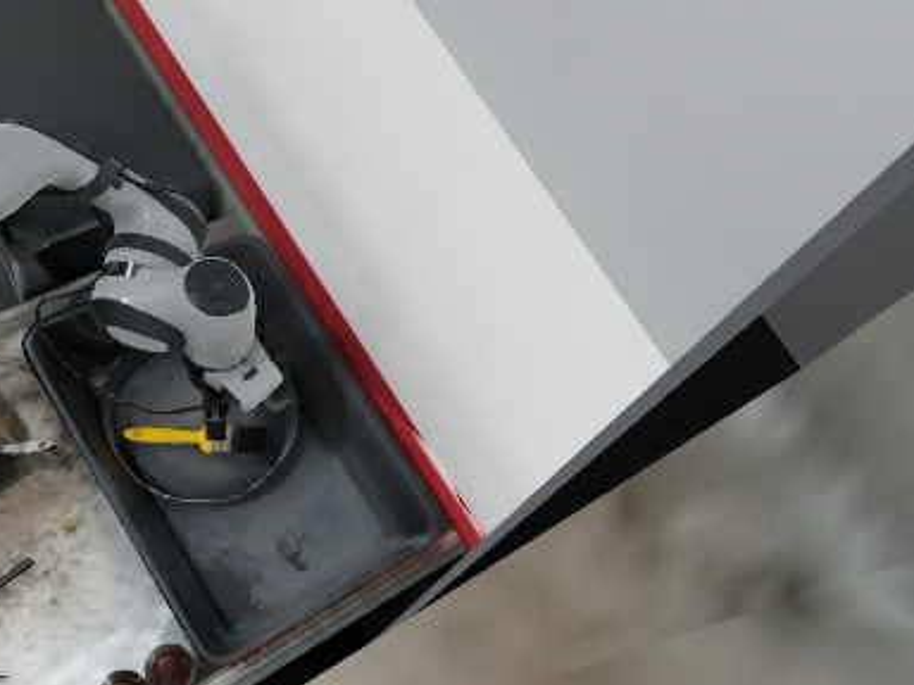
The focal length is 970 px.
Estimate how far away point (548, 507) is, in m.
2.580
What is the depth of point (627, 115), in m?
0.698
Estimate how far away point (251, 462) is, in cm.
149.8
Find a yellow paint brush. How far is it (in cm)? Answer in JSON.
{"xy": [248, 434], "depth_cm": 149.6}
